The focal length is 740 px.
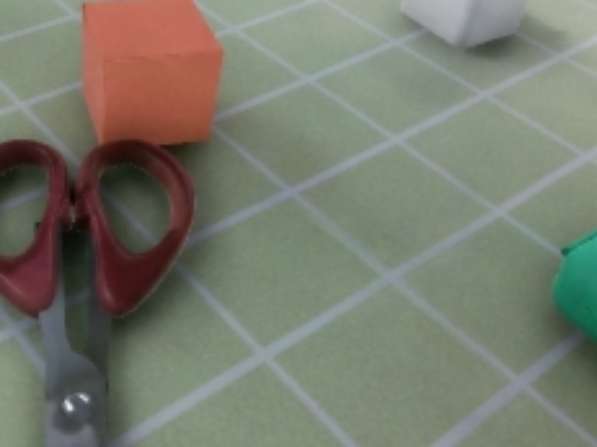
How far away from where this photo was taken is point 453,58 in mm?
301

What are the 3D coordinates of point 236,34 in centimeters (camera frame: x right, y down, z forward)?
(-2.5, -7.2, 28.6)

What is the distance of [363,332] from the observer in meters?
0.196

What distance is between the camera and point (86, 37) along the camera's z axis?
21.9 cm

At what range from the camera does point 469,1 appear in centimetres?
29.1

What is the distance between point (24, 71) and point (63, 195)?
75 millimetres

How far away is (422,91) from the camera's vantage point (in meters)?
0.281

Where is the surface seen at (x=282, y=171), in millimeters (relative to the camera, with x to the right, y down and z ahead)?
(-6, -16, 234)

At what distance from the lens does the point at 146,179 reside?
0.218 metres

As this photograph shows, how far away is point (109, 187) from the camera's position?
0.213 m

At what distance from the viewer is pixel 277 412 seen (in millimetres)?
174

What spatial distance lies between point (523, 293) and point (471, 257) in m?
0.016
